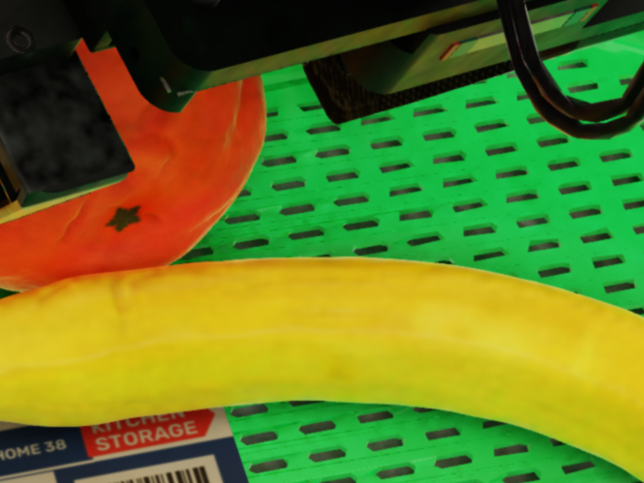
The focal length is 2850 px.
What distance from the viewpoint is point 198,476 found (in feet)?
1.793

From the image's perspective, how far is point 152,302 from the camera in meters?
0.533

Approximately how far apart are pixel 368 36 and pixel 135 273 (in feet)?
0.328

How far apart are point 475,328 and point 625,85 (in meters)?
0.106

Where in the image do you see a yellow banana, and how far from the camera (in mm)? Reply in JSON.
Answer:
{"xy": [214, 316], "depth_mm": 535}

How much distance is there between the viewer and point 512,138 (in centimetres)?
61.1

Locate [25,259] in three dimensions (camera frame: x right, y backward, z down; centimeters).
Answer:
(-5.6, -53.9, 0.3)

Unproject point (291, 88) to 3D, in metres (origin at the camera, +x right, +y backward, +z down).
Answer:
(-0.006, -0.615, -0.033)

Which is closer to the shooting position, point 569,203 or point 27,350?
point 27,350

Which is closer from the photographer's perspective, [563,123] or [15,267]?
[563,123]

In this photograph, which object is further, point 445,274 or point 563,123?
point 445,274

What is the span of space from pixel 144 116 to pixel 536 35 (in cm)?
7.8

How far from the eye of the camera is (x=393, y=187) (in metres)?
0.599

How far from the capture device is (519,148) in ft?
1.999

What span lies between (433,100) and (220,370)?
105 millimetres

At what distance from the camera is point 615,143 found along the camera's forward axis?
61.3 cm

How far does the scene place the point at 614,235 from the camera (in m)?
0.596

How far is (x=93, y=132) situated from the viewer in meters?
0.454
